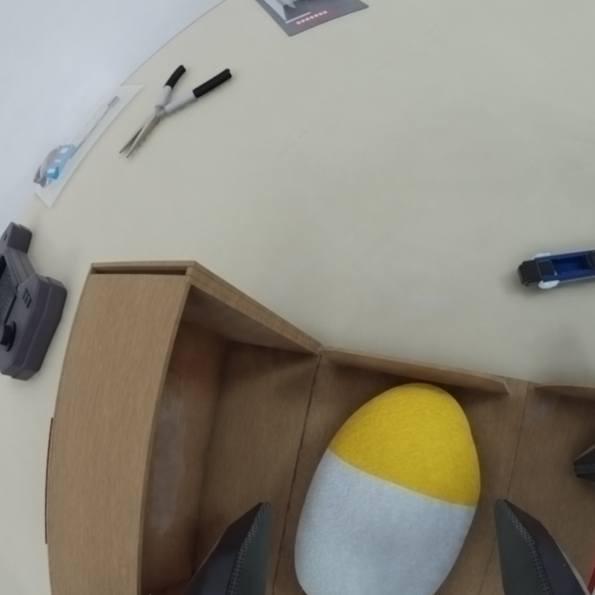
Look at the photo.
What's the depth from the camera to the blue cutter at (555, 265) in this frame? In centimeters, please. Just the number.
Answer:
13.8
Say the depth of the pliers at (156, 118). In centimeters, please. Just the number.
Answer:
31.7
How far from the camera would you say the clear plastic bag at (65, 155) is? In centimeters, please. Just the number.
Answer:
36.9
